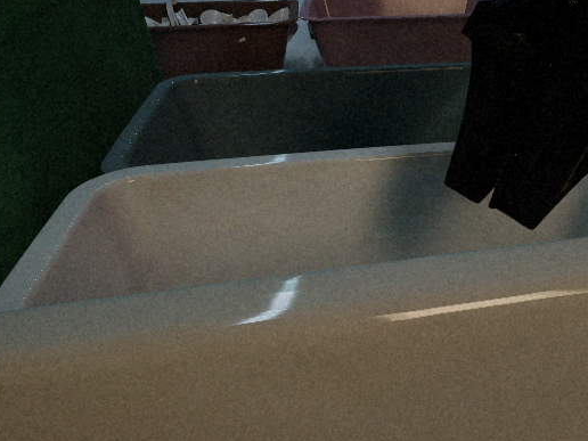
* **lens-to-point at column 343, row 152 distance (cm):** 34.1
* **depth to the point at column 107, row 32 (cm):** 50.5
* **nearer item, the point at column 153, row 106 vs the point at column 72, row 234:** point at column 72, row 234
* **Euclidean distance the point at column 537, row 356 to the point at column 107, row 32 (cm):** 47.0
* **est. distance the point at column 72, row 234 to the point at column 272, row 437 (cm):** 19.1
